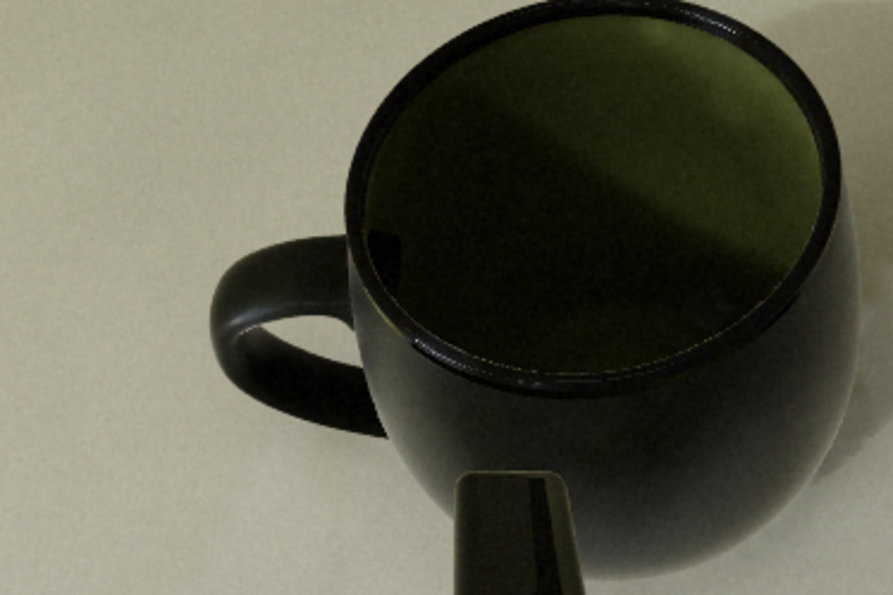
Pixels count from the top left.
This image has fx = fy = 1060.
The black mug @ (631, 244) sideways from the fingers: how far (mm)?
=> right by 43 mm
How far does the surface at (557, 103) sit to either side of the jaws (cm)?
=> right by 1.9 cm
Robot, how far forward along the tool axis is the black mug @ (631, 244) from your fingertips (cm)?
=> about 17.0 cm
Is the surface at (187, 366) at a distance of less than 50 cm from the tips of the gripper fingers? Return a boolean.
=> true
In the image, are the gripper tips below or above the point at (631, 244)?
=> below
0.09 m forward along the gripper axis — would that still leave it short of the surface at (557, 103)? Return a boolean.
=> true
